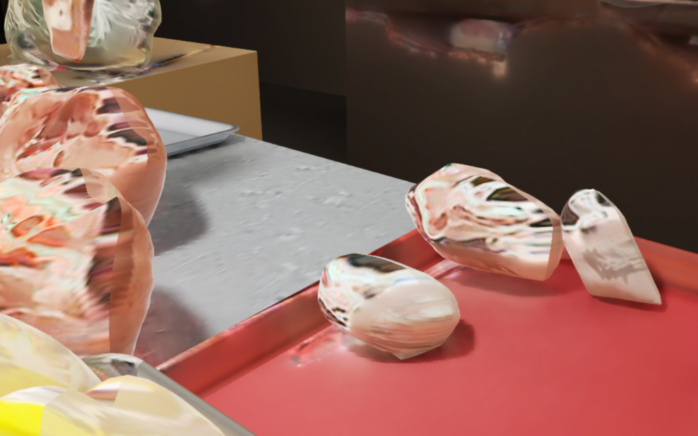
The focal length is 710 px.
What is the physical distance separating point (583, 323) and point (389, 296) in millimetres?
180

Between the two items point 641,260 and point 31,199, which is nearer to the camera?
point 31,199

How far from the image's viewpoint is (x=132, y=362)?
17.36 inches

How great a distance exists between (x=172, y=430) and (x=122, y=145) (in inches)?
17.39

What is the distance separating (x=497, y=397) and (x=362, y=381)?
3.83 inches

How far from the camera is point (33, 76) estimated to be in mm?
1032

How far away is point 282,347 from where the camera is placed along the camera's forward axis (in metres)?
0.560

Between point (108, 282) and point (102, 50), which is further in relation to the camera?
point (102, 50)

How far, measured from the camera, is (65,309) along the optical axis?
1.570 feet

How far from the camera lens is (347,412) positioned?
1.605 ft

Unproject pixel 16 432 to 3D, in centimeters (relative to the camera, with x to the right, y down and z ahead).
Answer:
(-10.9, 7.0, 23.2)

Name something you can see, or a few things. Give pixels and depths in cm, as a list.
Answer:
- whitish meat chunk (589, 222): 59.9 cm

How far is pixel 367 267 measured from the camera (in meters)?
0.545

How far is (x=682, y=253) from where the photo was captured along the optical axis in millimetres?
641

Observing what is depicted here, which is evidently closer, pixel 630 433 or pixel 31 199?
pixel 630 433

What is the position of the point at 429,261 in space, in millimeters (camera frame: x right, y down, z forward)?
(78, 42, 691)

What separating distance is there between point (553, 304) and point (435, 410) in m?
0.186

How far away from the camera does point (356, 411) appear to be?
491mm
